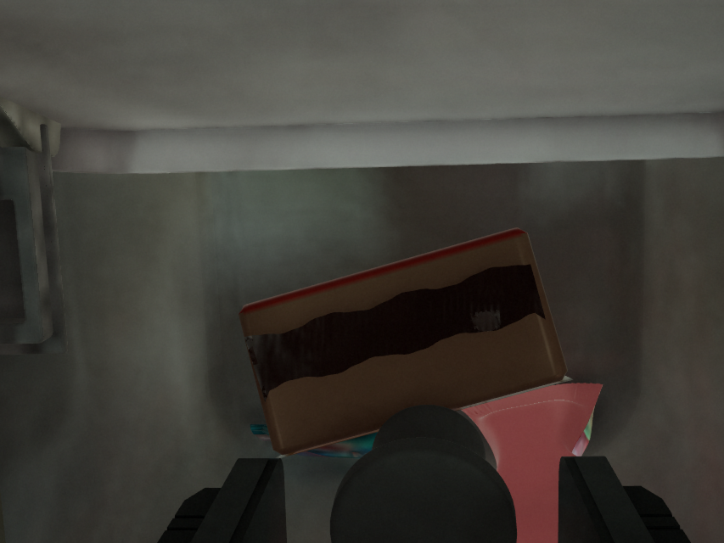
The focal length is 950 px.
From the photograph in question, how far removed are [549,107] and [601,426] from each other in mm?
176

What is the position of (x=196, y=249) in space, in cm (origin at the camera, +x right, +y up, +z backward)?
(-4.8, 0.6, -27.5)

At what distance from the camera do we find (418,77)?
0.11m

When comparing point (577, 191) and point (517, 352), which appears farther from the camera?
point (577, 191)

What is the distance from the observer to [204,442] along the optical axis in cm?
27.1

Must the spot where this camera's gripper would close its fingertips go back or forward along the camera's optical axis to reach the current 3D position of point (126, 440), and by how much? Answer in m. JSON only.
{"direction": "forward", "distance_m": 0.063}

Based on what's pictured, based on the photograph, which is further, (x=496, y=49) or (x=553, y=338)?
(x=553, y=338)

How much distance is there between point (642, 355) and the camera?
10.85 inches

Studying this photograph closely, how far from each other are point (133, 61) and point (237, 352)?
0.646 ft

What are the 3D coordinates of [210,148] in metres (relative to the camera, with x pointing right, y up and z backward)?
(-0.023, 0.019, -0.145)

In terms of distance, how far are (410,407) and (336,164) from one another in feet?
0.17

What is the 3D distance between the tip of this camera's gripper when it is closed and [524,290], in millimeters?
48

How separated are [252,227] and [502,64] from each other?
0.19 metres

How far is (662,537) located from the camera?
5.07 inches

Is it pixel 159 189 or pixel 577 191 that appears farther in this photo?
pixel 577 191

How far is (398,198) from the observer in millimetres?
283

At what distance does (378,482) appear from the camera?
15.1 centimetres

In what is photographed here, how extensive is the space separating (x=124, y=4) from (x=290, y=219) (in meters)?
0.20

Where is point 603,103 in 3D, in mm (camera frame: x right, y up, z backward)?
(33, 23, -131)

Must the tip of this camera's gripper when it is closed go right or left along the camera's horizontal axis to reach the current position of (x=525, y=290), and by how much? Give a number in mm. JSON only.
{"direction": "right", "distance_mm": 21}

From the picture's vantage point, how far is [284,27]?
0.09 m

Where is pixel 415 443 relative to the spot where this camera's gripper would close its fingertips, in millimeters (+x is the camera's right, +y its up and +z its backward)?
(-1, 13, 0)

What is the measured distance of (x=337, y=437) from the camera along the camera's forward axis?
179mm

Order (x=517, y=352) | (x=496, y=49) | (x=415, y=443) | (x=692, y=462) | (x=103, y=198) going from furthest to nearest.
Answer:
(x=692, y=462), (x=103, y=198), (x=517, y=352), (x=415, y=443), (x=496, y=49)

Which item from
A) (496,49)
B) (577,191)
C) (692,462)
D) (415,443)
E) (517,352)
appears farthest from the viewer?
(577,191)

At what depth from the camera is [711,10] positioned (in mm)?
88

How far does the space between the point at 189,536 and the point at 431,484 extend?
0.128ft
